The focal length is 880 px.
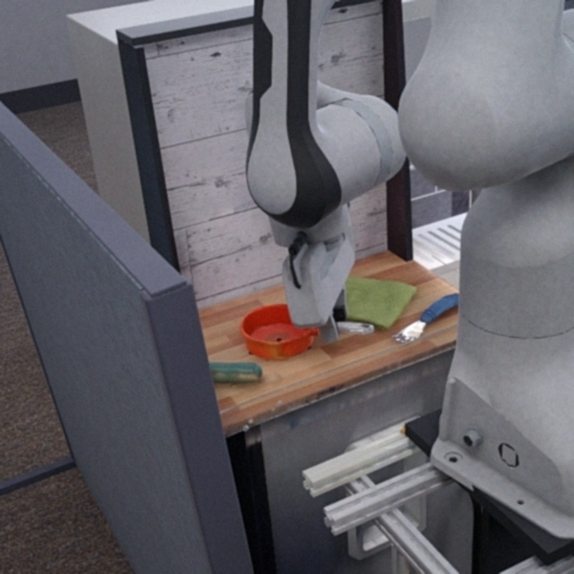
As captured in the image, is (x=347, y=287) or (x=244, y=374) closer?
(x=244, y=374)

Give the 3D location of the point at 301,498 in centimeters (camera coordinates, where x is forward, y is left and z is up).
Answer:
(104.9, -1.8, -25.2)

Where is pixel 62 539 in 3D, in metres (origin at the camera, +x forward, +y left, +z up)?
(1.542, 0.394, -0.442)

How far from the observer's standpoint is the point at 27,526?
1576 mm

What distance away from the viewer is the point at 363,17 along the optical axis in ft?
3.583

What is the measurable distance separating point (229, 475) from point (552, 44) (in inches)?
17.76

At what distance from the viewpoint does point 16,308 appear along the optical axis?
2.298 m

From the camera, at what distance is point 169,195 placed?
41.81 inches

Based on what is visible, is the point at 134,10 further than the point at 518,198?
Yes

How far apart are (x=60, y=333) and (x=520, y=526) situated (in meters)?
0.718

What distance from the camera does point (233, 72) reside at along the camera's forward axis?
103.6cm

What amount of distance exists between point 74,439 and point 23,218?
0.559m

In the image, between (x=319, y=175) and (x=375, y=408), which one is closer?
(x=319, y=175)

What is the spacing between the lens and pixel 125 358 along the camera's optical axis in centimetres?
85.7

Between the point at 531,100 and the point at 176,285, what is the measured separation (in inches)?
11.67

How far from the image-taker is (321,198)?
2.656 ft

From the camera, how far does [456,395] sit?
2.619 ft
